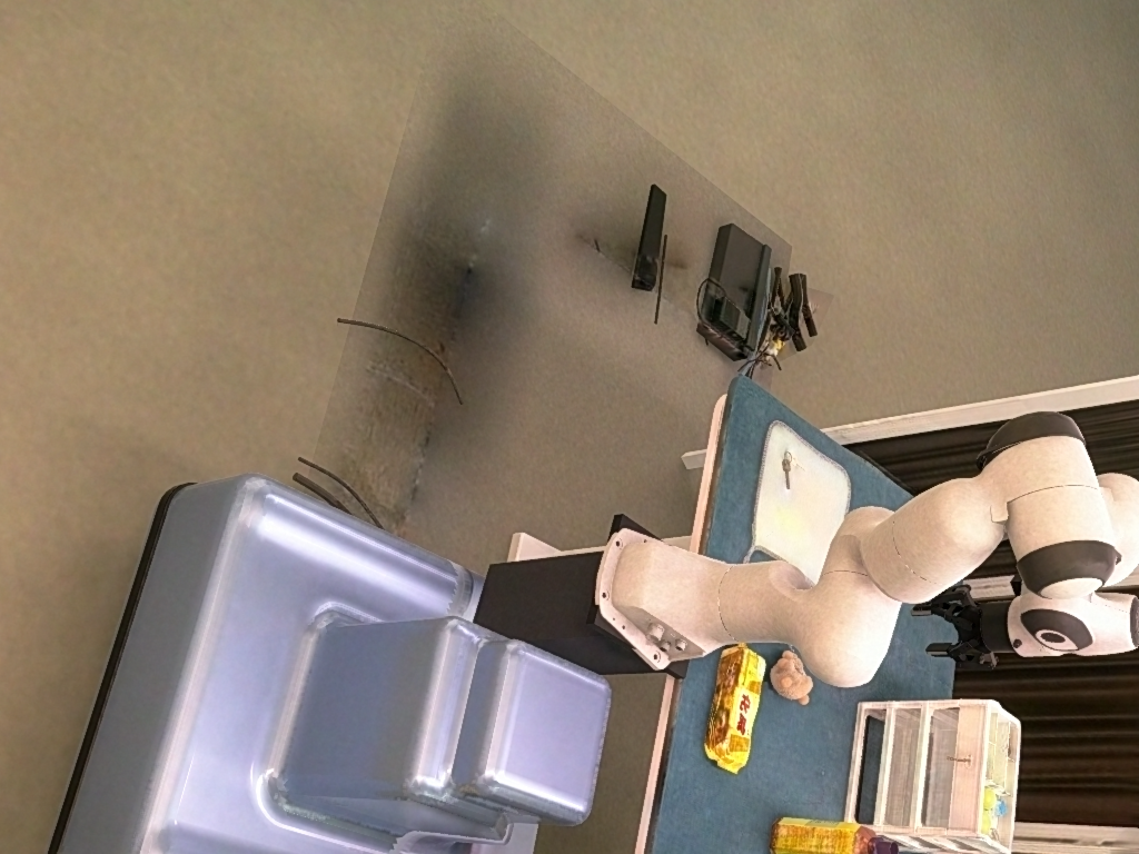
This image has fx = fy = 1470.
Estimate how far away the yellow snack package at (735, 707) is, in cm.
225.4
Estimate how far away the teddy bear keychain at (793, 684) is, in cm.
240.3
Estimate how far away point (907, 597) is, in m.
1.785
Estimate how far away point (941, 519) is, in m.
1.674
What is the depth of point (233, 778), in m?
2.029
